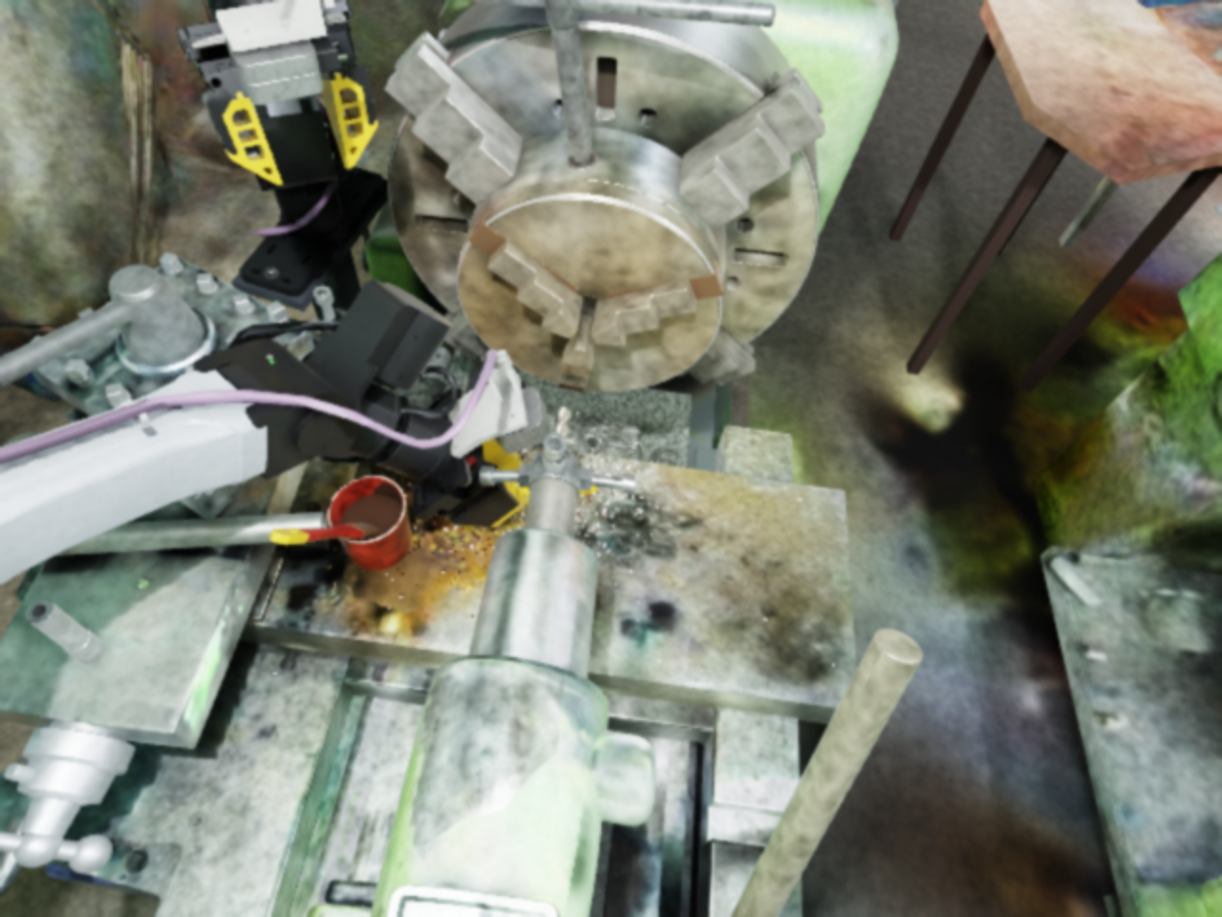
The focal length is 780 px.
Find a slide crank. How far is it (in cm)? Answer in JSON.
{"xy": [62, 768], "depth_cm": 49.9}
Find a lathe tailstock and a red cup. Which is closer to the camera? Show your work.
Lathe tailstock: at (526, 719), depth ≈ 42.7 cm
Red cup: at (386, 501), depth ≈ 66.2 cm
Depths: 42.7 < 66.2
Closer to the camera: lathe tailstock
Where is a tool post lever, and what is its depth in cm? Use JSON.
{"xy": [140, 321], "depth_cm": 52.6}
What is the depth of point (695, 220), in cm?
62.0
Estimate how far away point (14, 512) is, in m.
0.38
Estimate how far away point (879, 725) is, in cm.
31.0
